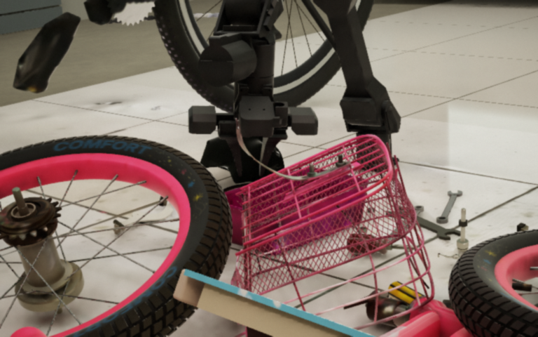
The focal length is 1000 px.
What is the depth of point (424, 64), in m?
2.76
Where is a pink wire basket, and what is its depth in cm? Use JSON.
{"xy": [340, 164], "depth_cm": 116.5}
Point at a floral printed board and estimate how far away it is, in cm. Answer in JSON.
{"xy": [202, 286], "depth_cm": 66.6}
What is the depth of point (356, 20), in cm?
165.4
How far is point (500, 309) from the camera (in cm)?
92.7
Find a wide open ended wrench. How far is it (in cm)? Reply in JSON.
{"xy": [424, 222], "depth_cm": 148.3}
